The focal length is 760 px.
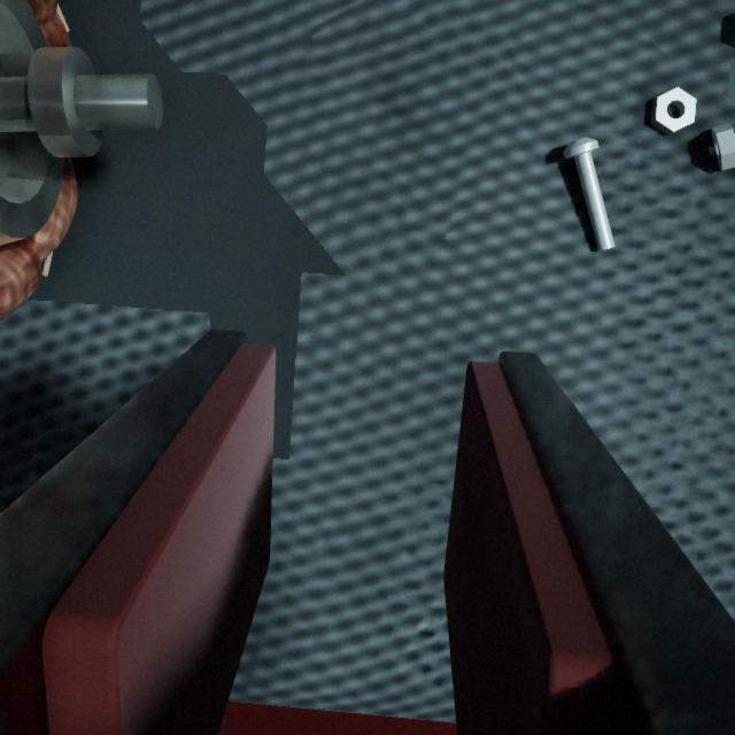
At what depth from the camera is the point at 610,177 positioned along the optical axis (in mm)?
151

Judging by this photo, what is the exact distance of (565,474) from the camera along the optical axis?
0.150 feet

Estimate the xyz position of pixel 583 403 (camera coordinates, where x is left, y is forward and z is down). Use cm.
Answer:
(-4.4, 15.3, 0.7)

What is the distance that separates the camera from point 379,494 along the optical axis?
6.16 inches

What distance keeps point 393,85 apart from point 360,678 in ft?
0.399

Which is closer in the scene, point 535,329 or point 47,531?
point 47,531

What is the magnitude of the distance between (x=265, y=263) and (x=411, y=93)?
0.147 feet

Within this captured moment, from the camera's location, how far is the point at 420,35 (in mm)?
151

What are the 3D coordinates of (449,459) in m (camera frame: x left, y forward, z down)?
(-0.017, 0.155, 0.019)

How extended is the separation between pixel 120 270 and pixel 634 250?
10.4cm

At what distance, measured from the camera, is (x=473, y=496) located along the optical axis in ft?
0.189

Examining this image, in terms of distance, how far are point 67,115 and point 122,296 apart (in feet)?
0.168

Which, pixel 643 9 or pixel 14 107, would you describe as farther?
pixel 643 9

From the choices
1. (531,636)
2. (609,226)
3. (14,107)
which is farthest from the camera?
(609,226)

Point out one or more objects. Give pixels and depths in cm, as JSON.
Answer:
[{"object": "small silver nut", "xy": [689, 102], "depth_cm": 14.7}, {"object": "silver screw", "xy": [587, 167], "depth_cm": 14.6}]

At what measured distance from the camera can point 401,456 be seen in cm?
15.6

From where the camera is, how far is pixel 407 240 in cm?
15.3

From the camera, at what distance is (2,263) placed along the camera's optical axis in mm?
128
